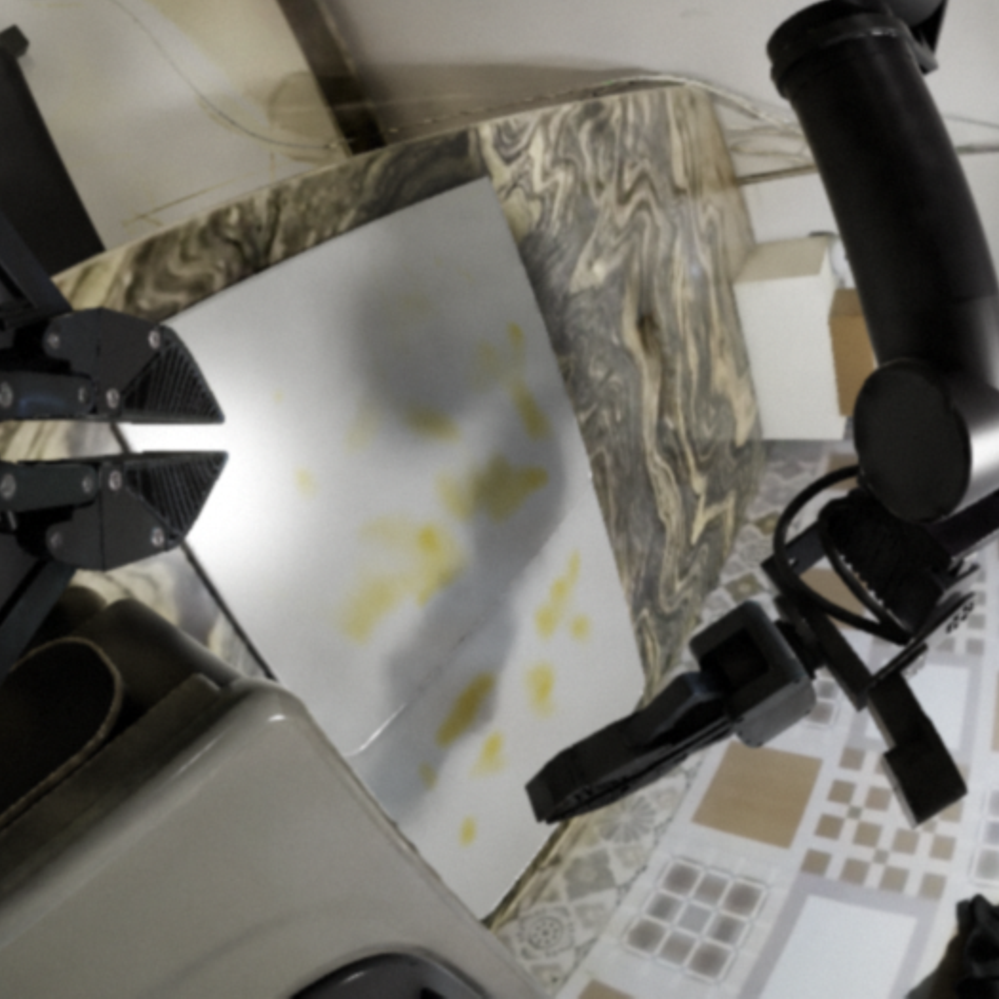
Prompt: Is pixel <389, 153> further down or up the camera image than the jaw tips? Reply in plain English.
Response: Pixel <389, 153> is further up in the camera image.

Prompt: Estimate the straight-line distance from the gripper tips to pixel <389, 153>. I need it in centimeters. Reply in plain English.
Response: Around 28.1 cm, I'd say.

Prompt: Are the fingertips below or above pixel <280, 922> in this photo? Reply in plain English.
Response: The fingertips appear above pixel <280, 922> in the photo.

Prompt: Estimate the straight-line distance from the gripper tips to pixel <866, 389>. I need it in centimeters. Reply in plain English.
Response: Around 28.7 cm, I'd say.

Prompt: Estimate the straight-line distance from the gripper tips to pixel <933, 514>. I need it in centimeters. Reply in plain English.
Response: Around 30.2 cm, I'd say.

